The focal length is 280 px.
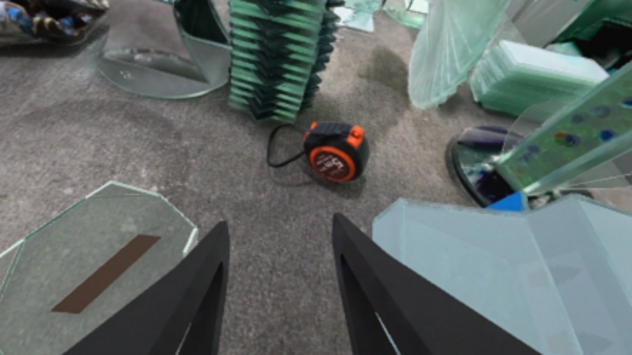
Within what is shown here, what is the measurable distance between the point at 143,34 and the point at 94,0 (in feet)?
0.416

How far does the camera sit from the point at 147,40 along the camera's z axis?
0.305m

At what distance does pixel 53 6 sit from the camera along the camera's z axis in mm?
307

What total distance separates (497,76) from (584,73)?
102 millimetres

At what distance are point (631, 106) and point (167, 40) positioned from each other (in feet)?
1.561

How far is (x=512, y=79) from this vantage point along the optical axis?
0.446m

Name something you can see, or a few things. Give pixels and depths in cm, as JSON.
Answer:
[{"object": "flat brown strip", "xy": [87, 290], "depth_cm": 20.4}]

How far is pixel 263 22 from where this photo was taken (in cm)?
25.1

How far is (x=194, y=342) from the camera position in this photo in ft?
0.286

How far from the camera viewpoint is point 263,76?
29.7cm

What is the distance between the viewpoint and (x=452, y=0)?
0.319 meters

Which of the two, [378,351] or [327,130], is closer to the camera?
[378,351]

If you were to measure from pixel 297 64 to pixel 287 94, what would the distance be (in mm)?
41

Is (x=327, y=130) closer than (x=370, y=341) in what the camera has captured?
No

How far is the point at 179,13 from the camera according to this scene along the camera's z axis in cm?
37.2

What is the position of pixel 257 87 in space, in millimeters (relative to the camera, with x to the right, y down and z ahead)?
(-73, -109, 313)

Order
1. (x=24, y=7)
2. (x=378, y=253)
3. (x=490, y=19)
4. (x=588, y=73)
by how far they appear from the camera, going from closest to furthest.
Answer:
(x=378, y=253) < (x=490, y=19) < (x=24, y=7) < (x=588, y=73)

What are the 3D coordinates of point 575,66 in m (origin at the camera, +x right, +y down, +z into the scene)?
(0.370, -0.169, 0.447)
